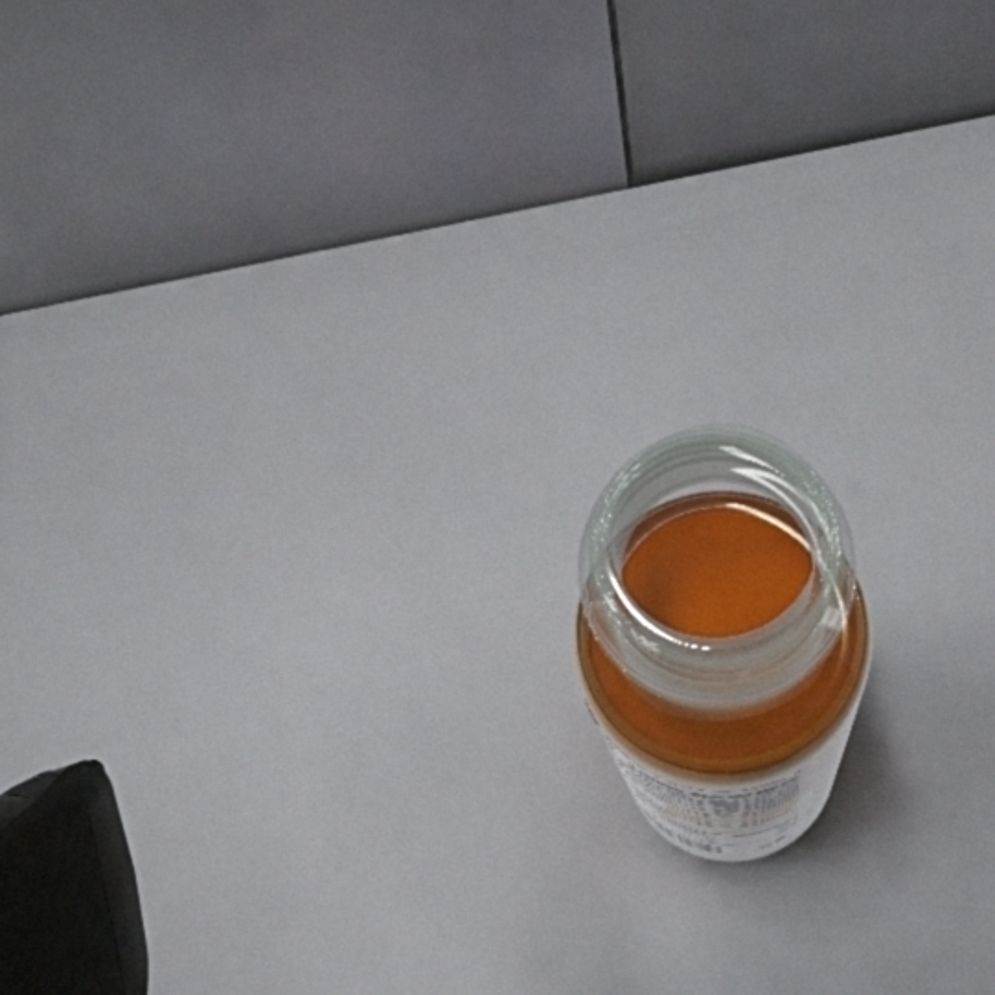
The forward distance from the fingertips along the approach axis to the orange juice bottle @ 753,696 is 8.7 centimetres.
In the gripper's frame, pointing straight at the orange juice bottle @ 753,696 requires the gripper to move down.
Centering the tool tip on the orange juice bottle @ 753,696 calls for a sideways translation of 0.5 centimetres to the right.
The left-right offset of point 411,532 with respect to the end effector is 8.1 centimetres to the left.
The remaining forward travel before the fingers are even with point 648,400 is 29.5 centimetres.
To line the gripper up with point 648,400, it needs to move 1.7 centimetres to the left.
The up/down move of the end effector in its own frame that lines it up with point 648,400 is 6.0 centimetres down.
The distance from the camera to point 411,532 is 41.1 centimetres.
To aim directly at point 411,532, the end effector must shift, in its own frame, down.
